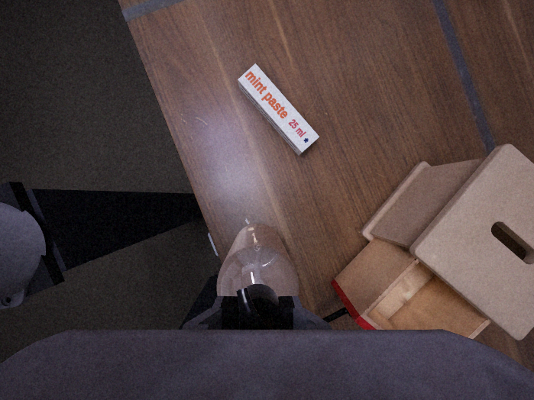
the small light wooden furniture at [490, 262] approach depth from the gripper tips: 5.6 cm
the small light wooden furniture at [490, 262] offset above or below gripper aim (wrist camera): up: 1.1 cm
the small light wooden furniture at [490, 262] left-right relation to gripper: right
